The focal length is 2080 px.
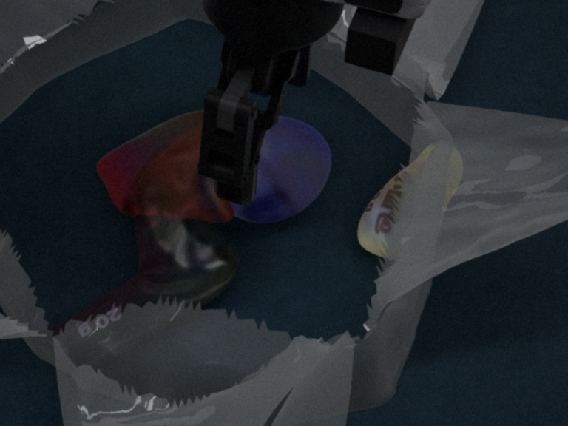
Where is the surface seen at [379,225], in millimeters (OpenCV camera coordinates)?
(55, 7, 1201)

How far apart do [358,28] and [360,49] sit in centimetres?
1.3

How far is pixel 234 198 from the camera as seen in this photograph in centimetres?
113.5

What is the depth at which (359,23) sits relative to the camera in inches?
40.01

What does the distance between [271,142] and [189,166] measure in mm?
51

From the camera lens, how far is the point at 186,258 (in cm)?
119.4

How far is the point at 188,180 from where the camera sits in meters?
1.210

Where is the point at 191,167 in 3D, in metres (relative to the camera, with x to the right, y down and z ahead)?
(-0.054, -0.026, 1.213)

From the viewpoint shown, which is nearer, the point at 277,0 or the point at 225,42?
the point at 277,0

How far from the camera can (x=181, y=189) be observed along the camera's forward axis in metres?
1.210

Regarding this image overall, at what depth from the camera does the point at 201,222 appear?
1210 millimetres

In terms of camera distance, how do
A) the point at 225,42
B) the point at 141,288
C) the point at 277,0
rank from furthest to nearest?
the point at 141,288 → the point at 225,42 → the point at 277,0

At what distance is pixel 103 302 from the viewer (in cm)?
118.3

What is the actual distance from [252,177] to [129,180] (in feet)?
0.398

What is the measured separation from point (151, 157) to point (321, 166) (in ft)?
0.331

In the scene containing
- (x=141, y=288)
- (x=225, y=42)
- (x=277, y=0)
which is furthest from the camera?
(x=141, y=288)

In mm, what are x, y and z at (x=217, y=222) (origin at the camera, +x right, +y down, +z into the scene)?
(-38, 5, 1212)

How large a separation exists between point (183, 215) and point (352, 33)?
235 mm

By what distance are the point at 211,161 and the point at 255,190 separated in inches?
2.26

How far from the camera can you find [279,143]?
1.202 metres

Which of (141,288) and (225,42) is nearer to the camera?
(225,42)

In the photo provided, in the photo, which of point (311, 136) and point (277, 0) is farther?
point (311, 136)

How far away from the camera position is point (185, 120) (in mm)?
1238
